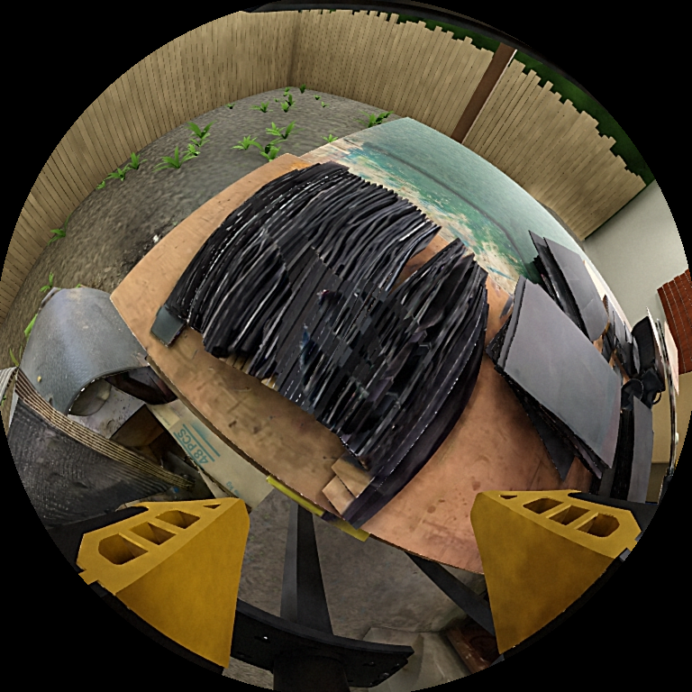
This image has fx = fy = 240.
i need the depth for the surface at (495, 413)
I'd estimate 0.204 meters.

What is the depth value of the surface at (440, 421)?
About 0.181 meters.

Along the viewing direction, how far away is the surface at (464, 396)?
Depth: 0.195 meters.

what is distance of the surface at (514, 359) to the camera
0.174 meters, roughly.

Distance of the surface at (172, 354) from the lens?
The surface at (172, 354) sits about 0.168 meters away.

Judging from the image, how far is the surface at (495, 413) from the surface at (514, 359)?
About 0.063 meters.

